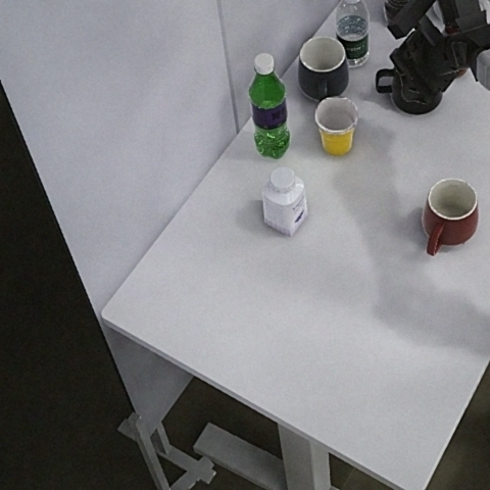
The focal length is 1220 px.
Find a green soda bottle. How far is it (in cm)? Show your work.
Location: (271, 109)
Endpoints: (251, 108), (286, 104)
Span in pixels = sqrt((286 - 251)**2 + (108 - 104)**2) = 35 px
Physical span ~ 5.8 cm
Depth = focal length * physical span / span in pixels = 1220 * 5.8 / 35 = 202.2 cm
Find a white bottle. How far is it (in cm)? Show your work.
Location: (277, 189)
Endpoints: (263, 203), (306, 200)
Span in pixels = sqrt((306 - 263)**2 + (203 - 200)**2) = 43 px
Physical span ~ 7.2 cm
Depth = focal length * physical span / span in pixels = 1220 * 7.2 / 43 = 204.3 cm
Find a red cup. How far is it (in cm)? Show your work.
Location: (455, 210)
Endpoints: (444, 178), (455, 245)
Span in pixels = sqrt((455 - 444)**2 + (245 - 178)**2) = 68 px
Physical span ~ 11.1 cm
Depth = focal length * physical span / span in pixels = 1220 * 11.1 / 68 = 199.1 cm
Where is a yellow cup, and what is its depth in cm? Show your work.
Location: (333, 114)
Endpoints: (314, 114), (358, 114)
Span in pixels = 358 - 314 = 44 px
Physical span ~ 7.4 cm
Depth = focal length * physical span / span in pixels = 1220 * 7.4 / 44 = 205.2 cm
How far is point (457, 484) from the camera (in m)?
2.602
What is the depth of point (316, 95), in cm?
216.2
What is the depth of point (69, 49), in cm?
156.0
